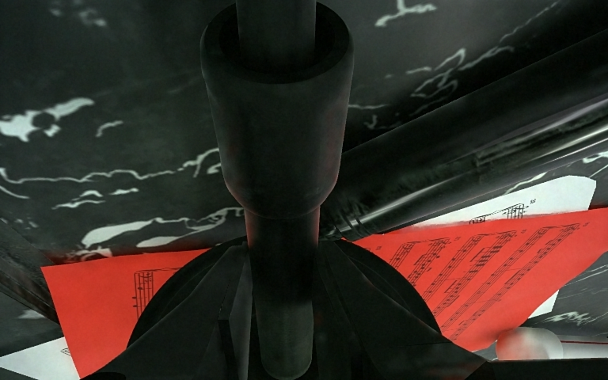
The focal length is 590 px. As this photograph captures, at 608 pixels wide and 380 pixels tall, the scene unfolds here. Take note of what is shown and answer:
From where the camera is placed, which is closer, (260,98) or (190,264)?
(260,98)

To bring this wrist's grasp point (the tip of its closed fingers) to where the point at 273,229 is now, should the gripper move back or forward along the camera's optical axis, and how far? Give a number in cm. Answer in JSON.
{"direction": "back", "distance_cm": 2.3}

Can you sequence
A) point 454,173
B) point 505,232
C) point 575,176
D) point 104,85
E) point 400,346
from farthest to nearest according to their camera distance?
point 505,232 > point 575,176 > point 454,173 > point 104,85 > point 400,346

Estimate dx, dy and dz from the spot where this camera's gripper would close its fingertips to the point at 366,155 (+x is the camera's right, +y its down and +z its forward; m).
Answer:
(0.025, -0.021, 0.045)

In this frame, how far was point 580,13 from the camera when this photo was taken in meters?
0.172

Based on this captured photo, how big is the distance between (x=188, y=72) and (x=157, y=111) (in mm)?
17

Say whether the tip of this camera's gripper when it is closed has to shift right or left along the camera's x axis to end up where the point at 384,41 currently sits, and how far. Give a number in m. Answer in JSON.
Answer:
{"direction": "right", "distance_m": 0.028}

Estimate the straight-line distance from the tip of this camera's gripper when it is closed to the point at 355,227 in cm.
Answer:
5.3

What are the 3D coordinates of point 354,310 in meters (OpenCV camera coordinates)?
(0.008, 0.020, 0.099)

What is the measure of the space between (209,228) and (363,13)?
109 mm

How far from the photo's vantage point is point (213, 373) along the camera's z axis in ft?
0.312

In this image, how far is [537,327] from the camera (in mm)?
464

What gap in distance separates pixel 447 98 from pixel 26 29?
0.125 meters

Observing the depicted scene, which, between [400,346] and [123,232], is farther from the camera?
[123,232]

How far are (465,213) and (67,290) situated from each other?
0.172 metres

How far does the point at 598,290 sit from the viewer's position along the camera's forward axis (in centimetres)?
41.6

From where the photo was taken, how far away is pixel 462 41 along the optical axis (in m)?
0.171

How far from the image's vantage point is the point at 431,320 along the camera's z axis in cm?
20.4

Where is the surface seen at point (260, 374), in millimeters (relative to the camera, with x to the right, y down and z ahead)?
(-14, 58, 184)

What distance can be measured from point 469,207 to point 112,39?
0.171 m

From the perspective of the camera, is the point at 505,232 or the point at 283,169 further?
the point at 505,232

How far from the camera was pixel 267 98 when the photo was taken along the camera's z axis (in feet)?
0.281

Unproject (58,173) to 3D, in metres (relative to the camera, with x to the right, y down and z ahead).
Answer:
(-0.075, -0.005, 0.180)

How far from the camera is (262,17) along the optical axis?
0.082m

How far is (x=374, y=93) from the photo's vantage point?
7.15 inches

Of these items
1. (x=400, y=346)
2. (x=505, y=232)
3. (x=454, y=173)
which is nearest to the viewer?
(x=400, y=346)

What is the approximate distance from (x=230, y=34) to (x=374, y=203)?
99 mm
